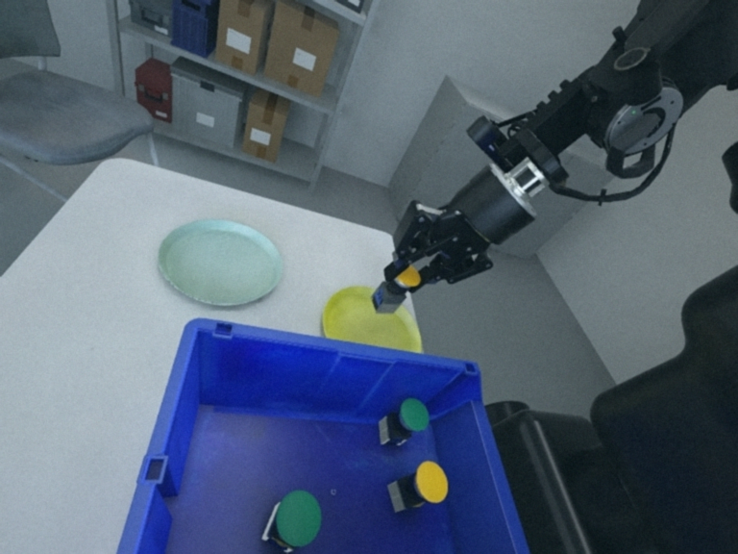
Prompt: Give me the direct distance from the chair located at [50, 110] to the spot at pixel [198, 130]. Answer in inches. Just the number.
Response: 31.4

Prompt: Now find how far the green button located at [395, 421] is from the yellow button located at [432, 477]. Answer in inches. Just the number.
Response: 3.1

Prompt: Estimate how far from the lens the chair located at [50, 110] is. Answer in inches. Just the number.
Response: 41.1

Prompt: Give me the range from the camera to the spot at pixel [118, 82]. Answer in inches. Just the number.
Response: 60.5

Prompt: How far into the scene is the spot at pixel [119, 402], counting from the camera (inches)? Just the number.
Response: 14.7

